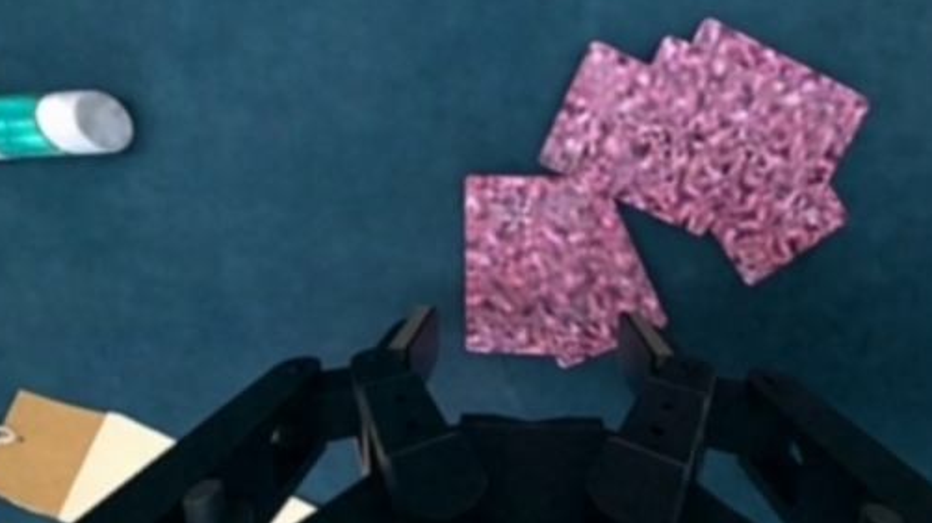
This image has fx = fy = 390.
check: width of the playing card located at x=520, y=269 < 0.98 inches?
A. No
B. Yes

A

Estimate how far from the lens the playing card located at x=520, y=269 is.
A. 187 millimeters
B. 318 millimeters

A

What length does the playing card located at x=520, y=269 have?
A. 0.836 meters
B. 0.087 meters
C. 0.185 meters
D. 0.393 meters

B

